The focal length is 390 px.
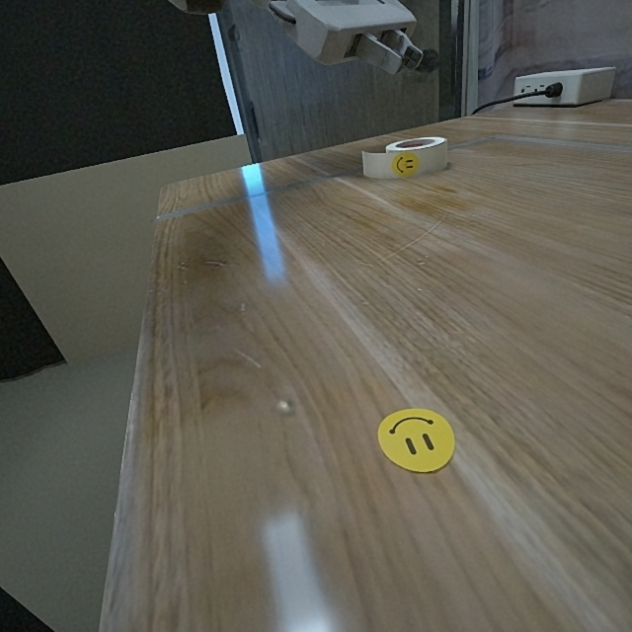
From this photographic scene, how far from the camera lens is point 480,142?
517 millimetres

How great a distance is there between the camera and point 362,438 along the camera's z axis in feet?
0.450

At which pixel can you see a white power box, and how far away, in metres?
[579,92], 0.611 metres

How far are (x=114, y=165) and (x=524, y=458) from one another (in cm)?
178.6

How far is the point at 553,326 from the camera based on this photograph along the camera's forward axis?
173 mm

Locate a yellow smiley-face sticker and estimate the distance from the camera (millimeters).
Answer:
(418,446), 129 millimeters

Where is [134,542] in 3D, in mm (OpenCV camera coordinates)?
(-55, 69, 118)

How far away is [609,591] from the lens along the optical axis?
0.294 feet

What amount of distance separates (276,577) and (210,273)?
0.723 feet

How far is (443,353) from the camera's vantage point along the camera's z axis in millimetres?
169

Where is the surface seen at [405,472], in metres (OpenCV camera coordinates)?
(0.028, 0.050, 0.123)

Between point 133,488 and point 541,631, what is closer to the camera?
point 541,631

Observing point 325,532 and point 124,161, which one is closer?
point 325,532

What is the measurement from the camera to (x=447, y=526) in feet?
0.352

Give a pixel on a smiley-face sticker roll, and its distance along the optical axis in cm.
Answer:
[405,152], 41.3 cm

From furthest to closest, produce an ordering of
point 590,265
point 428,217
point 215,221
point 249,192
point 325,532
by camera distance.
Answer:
1. point 249,192
2. point 215,221
3. point 428,217
4. point 590,265
5. point 325,532

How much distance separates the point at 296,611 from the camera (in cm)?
9.6

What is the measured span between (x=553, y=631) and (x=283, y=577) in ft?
0.207

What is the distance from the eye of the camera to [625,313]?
0.172 m

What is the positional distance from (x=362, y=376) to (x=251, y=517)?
7.1 cm
